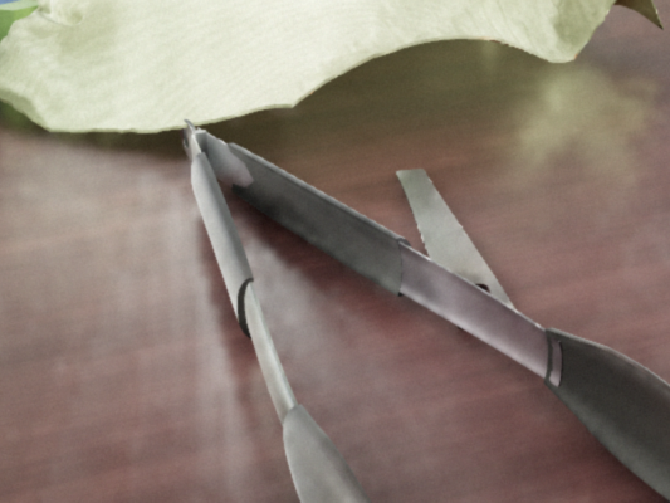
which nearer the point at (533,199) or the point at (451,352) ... the point at (451,352)
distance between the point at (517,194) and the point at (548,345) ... 155 mm
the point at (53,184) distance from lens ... 535 mm
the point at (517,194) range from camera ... 505 mm
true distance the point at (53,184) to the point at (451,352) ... 217 mm
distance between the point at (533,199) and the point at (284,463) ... 196 mm
